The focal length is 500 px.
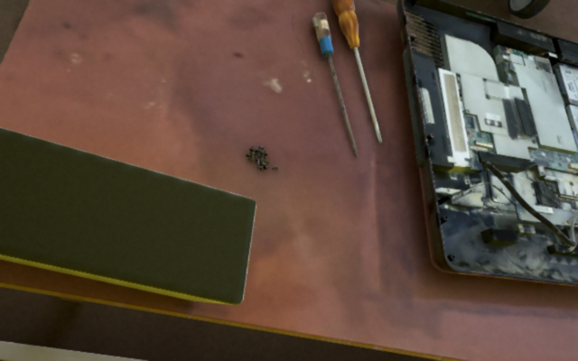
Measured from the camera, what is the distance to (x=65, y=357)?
753 mm

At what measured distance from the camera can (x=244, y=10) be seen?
1.845ft

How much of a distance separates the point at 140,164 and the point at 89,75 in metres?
0.100

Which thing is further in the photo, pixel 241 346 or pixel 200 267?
pixel 241 346

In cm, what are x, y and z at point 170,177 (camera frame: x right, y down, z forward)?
(-6.7, -0.2, 27.9)

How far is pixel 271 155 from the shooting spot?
498 mm

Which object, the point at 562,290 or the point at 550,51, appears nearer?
the point at 562,290

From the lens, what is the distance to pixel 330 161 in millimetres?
522

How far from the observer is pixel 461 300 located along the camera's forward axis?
51.2 cm

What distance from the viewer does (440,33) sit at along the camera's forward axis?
0.655 m

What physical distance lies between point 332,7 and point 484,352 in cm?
42.9

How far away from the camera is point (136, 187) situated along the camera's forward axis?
0.883ft

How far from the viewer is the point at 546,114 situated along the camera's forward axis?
2.112 ft

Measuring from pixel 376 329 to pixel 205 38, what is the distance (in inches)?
13.48

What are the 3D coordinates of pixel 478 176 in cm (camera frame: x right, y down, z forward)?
(22.0, -0.5, 57.6)

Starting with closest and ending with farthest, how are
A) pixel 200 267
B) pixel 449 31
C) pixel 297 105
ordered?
pixel 200 267 < pixel 297 105 < pixel 449 31

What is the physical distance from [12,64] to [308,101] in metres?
0.286

